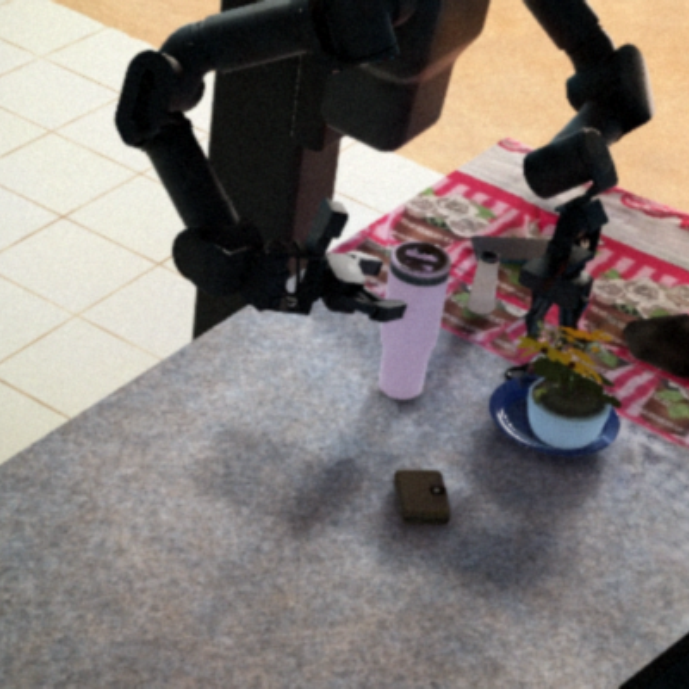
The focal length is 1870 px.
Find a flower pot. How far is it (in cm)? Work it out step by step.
Position in the image: (560, 424)
Edges: (528, 389), (605, 377)
Apparent size = sqrt((605 - 528)**2 + (389 - 377)**2) = 78 px
Real size ~ 11.9 cm
Depth = focal length * real size / apparent size = 1870 * 11.9 / 78 = 285.3 cm
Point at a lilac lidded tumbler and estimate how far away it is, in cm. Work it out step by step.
Position in the image: (403, 355)
Edges: (380, 326), (437, 335)
Apparent size = sqrt((437 - 380)**2 + (335 - 326)**2) = 58 px
Real size ~ 8.5 cm
Depth = focal length * real size / apparent size = 1870 * 8.5 / 58 = 274.1 cm
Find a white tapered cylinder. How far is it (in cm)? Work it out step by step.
Position in the image: (490, 274)
Edges: (479, 314), (487, 250)
Apparent size = sqrt((487 - 479)**2 + (314 - 250)**2) = 64 px
Real size ~ 10.9 cm
Depth = focal length * real size / apparent size = 1870 * 10.9 / 64 = 318.5 cm
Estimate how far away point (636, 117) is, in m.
3.003
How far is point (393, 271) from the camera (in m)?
2.740
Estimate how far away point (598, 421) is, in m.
2.760
